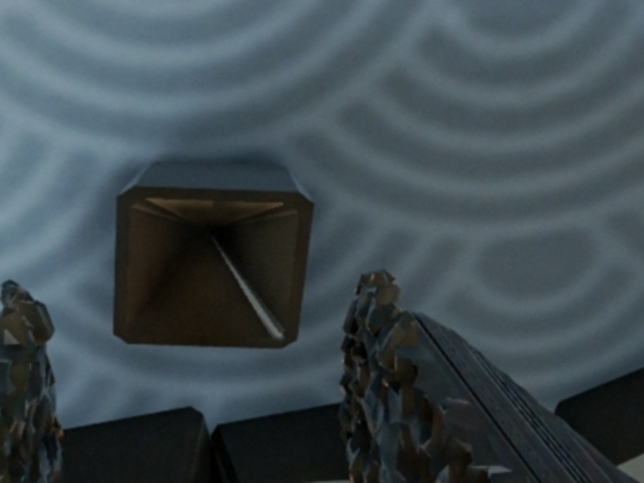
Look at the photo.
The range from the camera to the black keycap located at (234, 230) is 122 mm.
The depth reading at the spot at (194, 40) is 117 mm.
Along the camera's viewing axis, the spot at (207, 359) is 138 mm out.
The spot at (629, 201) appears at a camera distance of 132 mm.
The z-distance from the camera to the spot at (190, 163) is 122 mm.
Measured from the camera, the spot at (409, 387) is 82 mm away.
